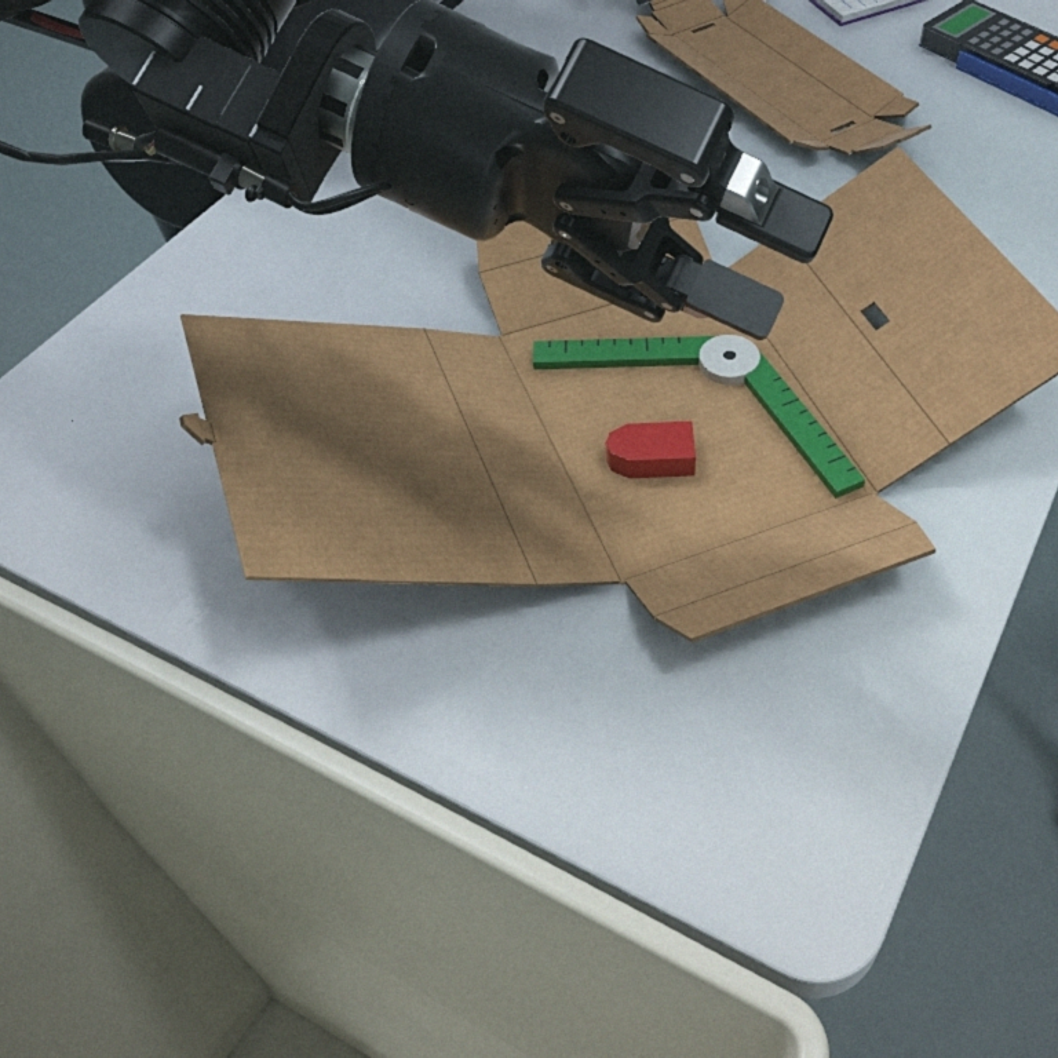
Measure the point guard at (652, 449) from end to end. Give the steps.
True size ~ 4.9 cm
Edges: (606, 452), (694, 448)
Apparent size = sqrt((694 - 606)**2 + (452 - 448)**2) = 88 px
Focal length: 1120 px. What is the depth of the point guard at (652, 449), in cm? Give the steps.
Distance = focal length * true size / apparent size = 1120 * 4.9 / 88 = 62.4 cm
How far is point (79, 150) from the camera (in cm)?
212.5
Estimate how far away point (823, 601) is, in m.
0.586
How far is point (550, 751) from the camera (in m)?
0.534
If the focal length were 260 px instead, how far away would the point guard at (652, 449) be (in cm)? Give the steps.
Distance = focal length * true size / apparent size = 260 * 4.9 / 88 = 14.5 cm
